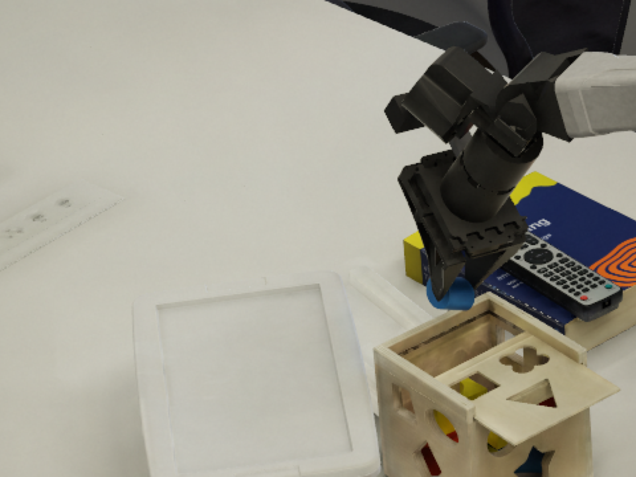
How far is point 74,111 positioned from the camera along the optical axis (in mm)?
3830

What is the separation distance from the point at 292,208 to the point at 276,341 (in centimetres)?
45.2

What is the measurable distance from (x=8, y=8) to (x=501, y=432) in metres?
1.272

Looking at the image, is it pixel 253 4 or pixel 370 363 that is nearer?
pixel 370 363

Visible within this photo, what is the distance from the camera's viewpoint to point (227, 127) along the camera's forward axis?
12.367ft

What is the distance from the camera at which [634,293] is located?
3340 millimetres

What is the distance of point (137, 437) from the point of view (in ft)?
10.714

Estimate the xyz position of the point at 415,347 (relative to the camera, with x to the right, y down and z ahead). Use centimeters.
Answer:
(9.0, 10.1, 313.2)

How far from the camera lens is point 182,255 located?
354.6 centimetres

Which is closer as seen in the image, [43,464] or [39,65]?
[43,464]

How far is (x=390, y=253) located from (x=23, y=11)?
0.744 metres

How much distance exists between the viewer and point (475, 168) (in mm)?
2944

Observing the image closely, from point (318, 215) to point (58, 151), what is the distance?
1.107 feet

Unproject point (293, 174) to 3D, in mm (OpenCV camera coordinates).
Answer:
(-26, -69, 3670)

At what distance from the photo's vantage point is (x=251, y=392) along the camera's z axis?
3104mm

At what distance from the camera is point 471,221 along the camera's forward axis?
9.839 feet

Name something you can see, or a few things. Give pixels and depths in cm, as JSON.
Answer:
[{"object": "wooden toy box", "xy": [555, 369], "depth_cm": 307.4}, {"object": "remote control", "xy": [555, 284], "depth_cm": 330.9}, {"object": "blue block", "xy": [455, 301], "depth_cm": 306.5}]

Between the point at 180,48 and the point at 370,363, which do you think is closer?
the point at 370,363
